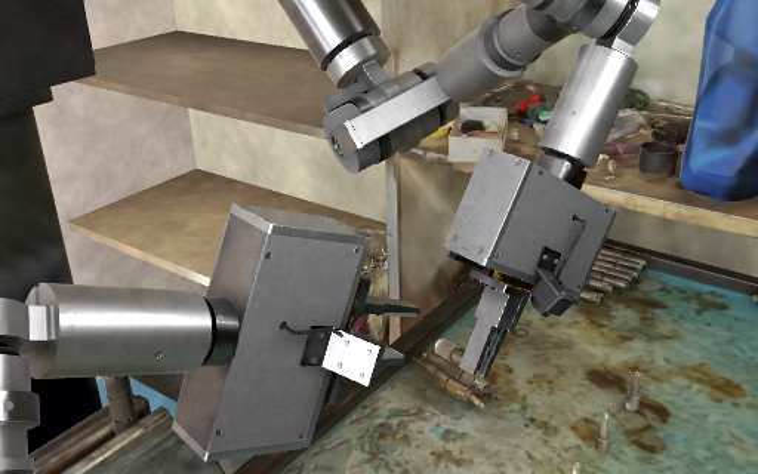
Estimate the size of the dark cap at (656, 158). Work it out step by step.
Real size ≈ 5.2 cm
Edges: (638, 156), (676, 162)
Size in pixels = √((676 - 638)² + (162 - 156)²) = 38 px
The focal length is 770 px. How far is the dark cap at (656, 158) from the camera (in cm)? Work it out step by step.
Distance from the camera = focal length · real size / size in pixels = 770 · 5.2 / 38 = 105.4 cm
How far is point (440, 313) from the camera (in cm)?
96.1
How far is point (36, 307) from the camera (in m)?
0.373
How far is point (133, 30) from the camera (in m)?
2.038
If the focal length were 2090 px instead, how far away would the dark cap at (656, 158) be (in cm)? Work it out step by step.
Distance from the camera = focal length · real size / size in pixels = 2090 · 5.2 / 38 = 286.0 cm
